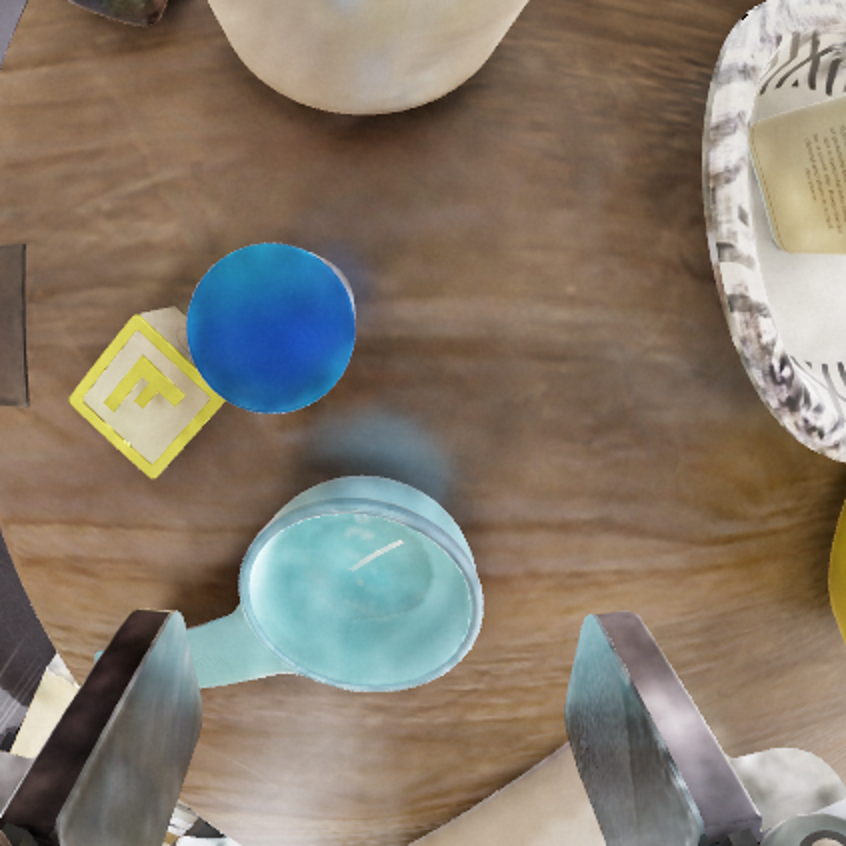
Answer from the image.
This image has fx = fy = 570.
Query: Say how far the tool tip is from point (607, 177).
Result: Looks like 14.1cm.
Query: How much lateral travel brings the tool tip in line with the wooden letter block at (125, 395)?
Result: That's 6.0cm to the left.
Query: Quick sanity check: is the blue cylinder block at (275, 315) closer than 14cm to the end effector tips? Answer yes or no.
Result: Yes.
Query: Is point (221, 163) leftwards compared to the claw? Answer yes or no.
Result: Yes.
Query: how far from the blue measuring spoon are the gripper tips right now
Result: The gap is 9.2cm.
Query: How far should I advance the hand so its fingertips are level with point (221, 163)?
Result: 9.0cm or so.
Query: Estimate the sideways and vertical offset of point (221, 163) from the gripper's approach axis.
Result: It's 4.5cm to the left and 8.2cm up.
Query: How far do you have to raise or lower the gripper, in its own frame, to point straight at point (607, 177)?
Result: It's 8.0cm up.
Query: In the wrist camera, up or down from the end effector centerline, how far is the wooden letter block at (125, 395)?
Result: Go 2.5cm up.
